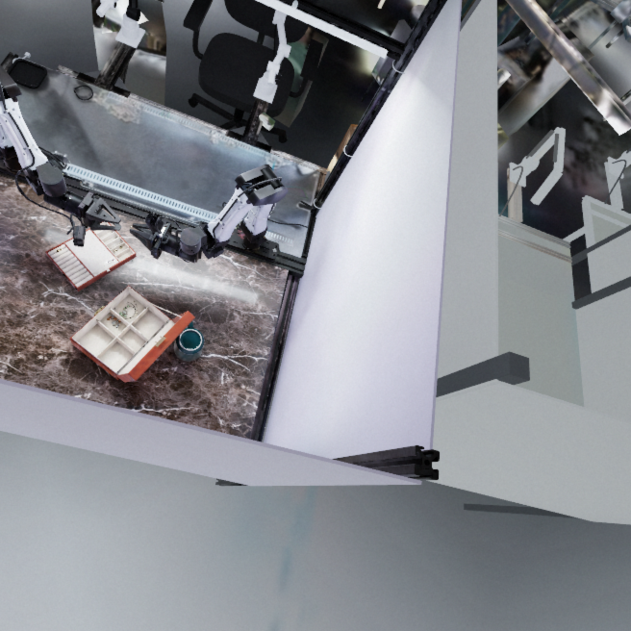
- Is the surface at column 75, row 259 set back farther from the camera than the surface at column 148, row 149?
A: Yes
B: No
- B
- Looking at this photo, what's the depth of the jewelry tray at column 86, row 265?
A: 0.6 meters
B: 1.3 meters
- B
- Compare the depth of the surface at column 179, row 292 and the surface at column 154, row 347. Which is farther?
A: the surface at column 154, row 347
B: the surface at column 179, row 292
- B
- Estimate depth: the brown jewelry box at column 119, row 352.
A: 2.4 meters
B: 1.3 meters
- B
